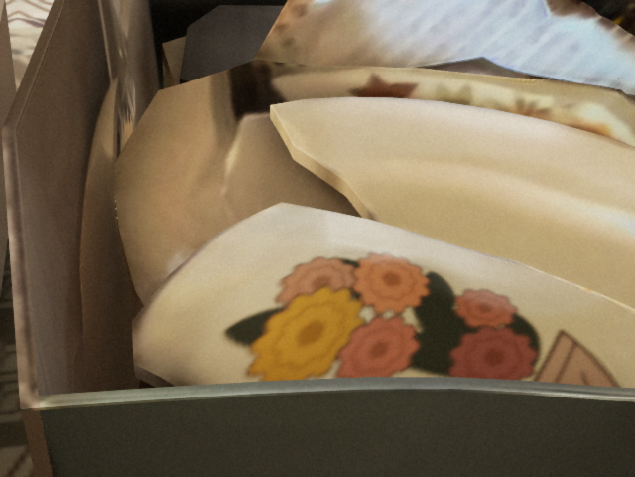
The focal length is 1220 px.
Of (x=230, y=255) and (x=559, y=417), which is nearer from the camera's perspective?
(x=559, y=417)

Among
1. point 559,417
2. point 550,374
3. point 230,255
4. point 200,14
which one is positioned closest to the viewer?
point 559,417

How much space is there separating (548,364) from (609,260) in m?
0.045

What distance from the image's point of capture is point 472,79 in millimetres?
339

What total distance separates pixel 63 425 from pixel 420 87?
0.183 m

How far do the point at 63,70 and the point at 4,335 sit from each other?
11.3 cm

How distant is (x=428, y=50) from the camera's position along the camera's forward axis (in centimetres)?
35.0

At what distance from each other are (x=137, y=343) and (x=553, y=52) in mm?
160

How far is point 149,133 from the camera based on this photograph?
315mm

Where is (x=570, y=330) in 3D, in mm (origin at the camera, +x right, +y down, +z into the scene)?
(51, 19, 247)

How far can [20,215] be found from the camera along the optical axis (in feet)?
0.723

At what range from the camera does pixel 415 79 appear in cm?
34.0

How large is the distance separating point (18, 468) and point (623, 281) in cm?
16.8

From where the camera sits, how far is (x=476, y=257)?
10.63 inches

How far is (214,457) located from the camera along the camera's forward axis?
19.2 centimetres

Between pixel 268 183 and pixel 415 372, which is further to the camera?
pixel 268 183

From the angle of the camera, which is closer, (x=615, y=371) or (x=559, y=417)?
(x=559, y=417)

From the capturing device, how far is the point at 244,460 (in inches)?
7.60

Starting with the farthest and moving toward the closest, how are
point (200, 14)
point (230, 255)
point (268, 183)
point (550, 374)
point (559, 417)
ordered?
point (200, 14) → point (268, 183) → point (230, 255) → point (550, 374) → point (559, 417)

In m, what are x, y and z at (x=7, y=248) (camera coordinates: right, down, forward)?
(-0.105, 0.004, 0.413)

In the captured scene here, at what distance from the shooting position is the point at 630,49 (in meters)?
0.341

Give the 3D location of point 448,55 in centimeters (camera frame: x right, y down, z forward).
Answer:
(3.8, -5.3, 34.9)

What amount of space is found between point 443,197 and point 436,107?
4.4 cm
